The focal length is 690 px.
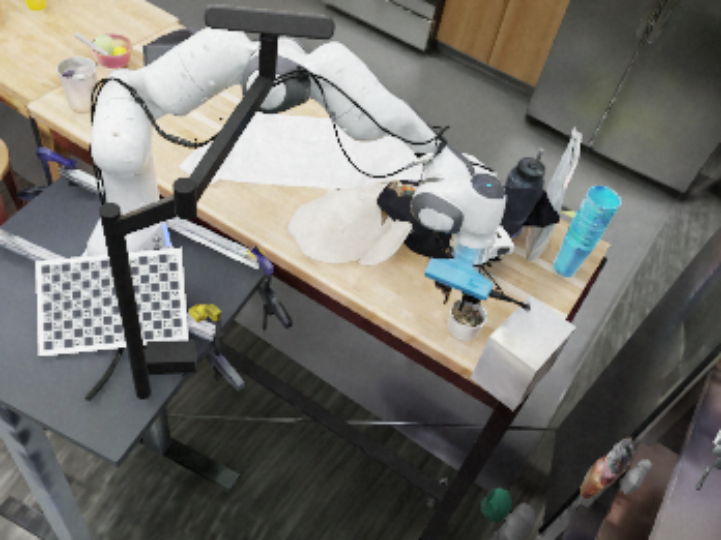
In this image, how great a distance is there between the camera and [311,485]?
2.356 metres

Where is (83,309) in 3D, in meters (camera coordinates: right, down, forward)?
(-0.572, 0.082, 1.416)

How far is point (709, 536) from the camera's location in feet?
3.899

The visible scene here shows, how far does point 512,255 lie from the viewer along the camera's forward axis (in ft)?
5.872

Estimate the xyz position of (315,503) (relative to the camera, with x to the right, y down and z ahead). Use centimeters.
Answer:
(-15.2, 79.7, 231.4)

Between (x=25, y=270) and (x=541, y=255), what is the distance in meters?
1.245

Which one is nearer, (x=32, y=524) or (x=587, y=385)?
(x=32, y=524)

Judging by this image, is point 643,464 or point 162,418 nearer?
point 643,464

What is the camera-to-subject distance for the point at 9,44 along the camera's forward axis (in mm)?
2077

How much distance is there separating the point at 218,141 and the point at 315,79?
346 mm

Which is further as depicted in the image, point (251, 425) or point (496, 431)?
point (251, 425)

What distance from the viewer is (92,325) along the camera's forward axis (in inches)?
55.47

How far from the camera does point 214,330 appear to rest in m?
1.440

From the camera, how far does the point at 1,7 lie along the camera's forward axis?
2122 millimetres

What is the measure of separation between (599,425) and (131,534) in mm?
1510

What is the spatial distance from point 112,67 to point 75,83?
25.4 cm

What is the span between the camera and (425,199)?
134.2cm

